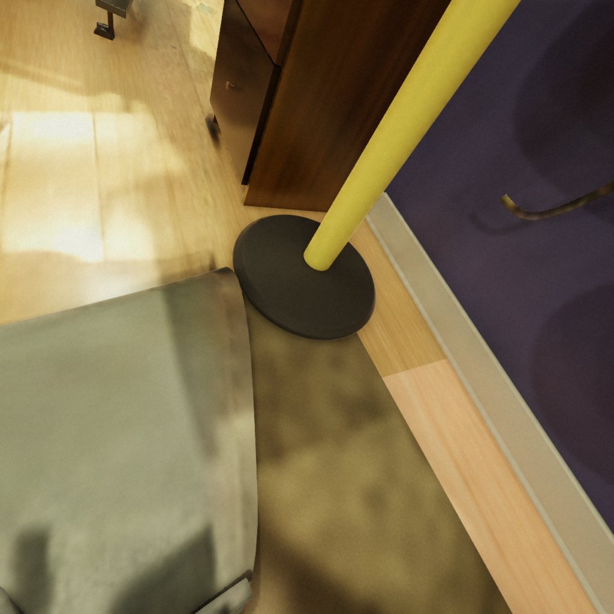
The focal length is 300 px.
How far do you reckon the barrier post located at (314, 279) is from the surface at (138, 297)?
32 cm
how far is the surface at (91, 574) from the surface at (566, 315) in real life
75 cm
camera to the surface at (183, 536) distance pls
30 cm
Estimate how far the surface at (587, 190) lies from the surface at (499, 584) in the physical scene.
67 cm
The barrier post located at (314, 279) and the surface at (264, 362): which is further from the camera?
The barrier post located at (314, 279)
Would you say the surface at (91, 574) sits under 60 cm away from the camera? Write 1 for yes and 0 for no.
1
